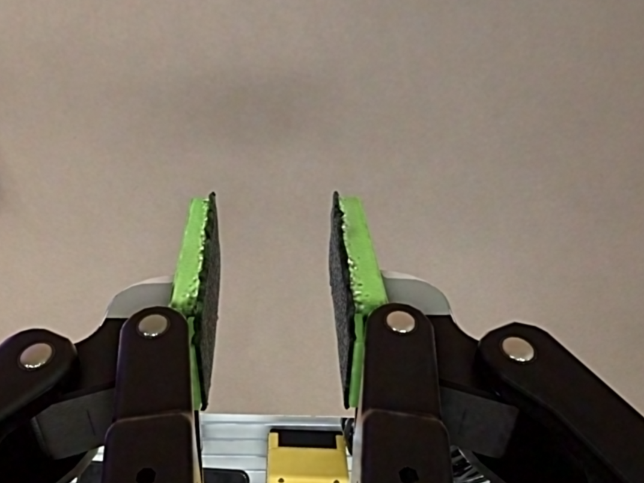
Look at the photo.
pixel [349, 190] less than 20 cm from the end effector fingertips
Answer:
yes
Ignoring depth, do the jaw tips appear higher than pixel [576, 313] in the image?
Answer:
yes
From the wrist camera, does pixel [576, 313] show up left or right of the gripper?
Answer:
right
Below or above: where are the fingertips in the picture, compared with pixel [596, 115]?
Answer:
below
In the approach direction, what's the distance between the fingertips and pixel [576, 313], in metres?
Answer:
0.087 m
